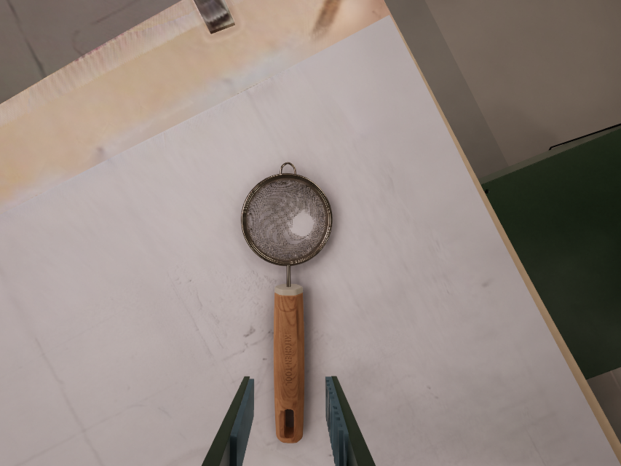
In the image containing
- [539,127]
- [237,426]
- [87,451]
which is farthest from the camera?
[539,127]

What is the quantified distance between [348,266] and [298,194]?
70 mm

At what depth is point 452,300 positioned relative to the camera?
19.7 cm

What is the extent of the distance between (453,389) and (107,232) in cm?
30.7

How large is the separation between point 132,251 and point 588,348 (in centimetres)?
92.4

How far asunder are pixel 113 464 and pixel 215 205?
0.232m

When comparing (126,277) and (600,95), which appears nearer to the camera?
(126,277)

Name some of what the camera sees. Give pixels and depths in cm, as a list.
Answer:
- wooden handled mesh strainer (290, 350): 17.3 cm

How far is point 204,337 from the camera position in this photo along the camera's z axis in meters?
0.187

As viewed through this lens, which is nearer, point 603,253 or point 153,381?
point 153,381

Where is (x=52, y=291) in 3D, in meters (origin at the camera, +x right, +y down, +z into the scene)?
(-0.216, 0.049, 0.181)

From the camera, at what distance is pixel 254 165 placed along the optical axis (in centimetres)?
18.8

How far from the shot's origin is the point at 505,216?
591 millimetres

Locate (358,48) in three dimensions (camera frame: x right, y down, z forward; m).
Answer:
(0.036, -0.146, 0.191)

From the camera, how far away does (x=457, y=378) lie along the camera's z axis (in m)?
0.198

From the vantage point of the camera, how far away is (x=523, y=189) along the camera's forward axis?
1.942ft

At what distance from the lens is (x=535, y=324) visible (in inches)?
7.89

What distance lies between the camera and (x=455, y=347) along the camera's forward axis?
0.198m
